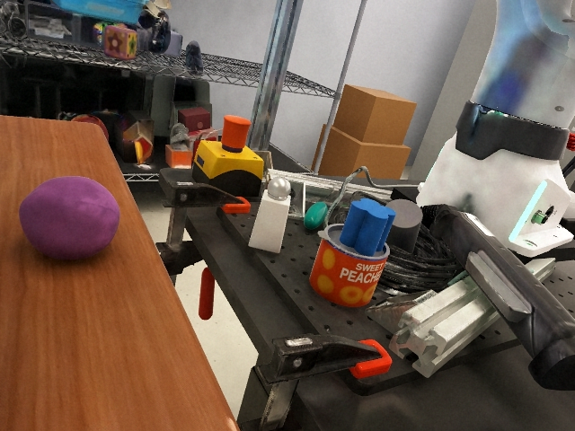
What's the straight distance from the clamp @ (173, 251) over to the point at (525, 224)?
A. 41.7 cm
B. 26.4 cm
=> A
quick check: the white salt shaker @ (271, 212) or the clamp @ (173, 251) closer to cam?
A. the clamp
B. the white salt shaker
=> B
Please report the distance between the lens and the point at (370, 284).
A. 38.5 cm
B. 18.9 cm
C. 9.2 cm
D. 4.5 cm
=> A
Give me the range from the camera to the blue flower-shaped block @ (375, 228).
A. 37.1 cm
B. 23.7 cm
=> A
Under 82 cm from the camera, the yellow emergency stop box @ (213, 167)?
A. No
B. Yes
=> B
Between the white salt shaker @ (271, 212) and the blue flower-shaped block @ (375, 228), what's the distance?
A. 22.4 cm
B. 15.9 cm
C. 7.9 cm
D. 11.2 cm
=> D
